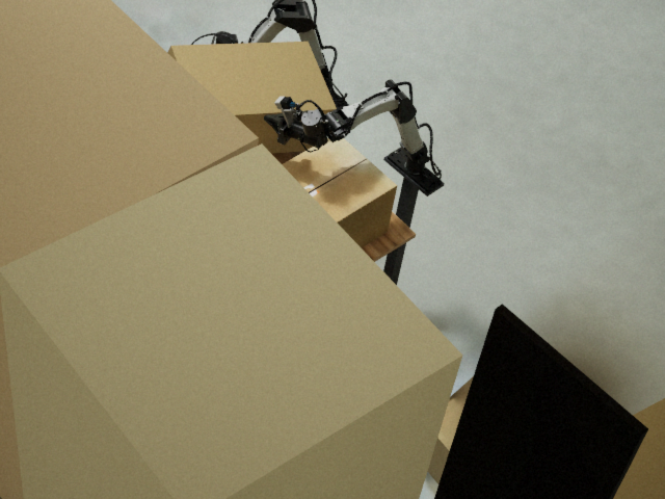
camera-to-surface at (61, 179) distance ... 9.2 feet
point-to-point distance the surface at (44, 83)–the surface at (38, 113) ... 0.3 feet
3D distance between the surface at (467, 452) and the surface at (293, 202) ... 2.2 feet
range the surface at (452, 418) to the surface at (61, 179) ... 7.8 feet
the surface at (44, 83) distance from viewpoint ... 9.7 feet
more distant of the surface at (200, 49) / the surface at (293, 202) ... the surface at (200, 49)
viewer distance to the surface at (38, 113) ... 9.5 feet
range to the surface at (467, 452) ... 10.0 feet
